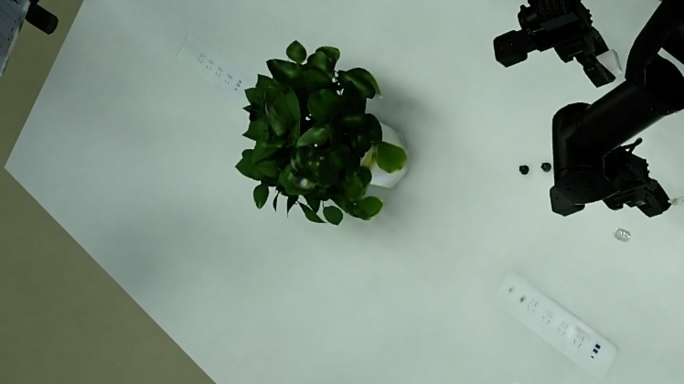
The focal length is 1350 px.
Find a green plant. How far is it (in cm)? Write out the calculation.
Location: (293, 165)
Opposite edges: (313, 222), (337, 48)
Span in the image = sqrt((337 - 313)^2 + (222 - 48)^2) = 176 px
Physical span: about 35.4 cm
Depth = focal length * physical span / span in the image = 1350 * 35.4 / 176 = 271.5 cm
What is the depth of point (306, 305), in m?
2.90
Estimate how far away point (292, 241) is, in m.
2.97
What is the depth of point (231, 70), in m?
3.20
